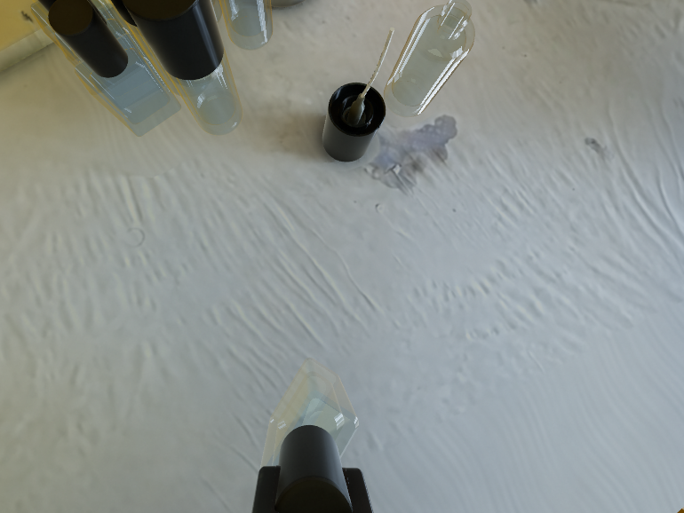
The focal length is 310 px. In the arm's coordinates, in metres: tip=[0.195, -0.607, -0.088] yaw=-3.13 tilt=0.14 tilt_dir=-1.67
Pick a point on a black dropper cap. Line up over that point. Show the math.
Black dropper cap: pixel (342, 136)
Where the gripper would land: (308, 478)
Offset right in the picture ≈ 0.023 m
Offset up in the picture ≈ 0.143 m
Picture right, in the arm's axes = (cos(yaw), sin(yaw)) = (cos(-3.13), sin(-3.13)) = (-1.000, -0.012)
Picture up, in the arm's axes = (-sin(yaw), cos(yaw)) = (0.012, -1.000)
Move = offset right × picture right + offset up × picture up = 0.023 × (-1.000, -0.012) + 0.143 × (0.012, -1.000) = (-0.021, -0.143) m
Goal = tip + move = (0.195, -0.607) + (-0.021, -0.143) = (0.174, -0.750) m
Distance to move = √((-0.021)² + (-0.143)²) = 0.145 m
Lined up already (within 0.02 m)? 0.145 ≥ 0.02, so no
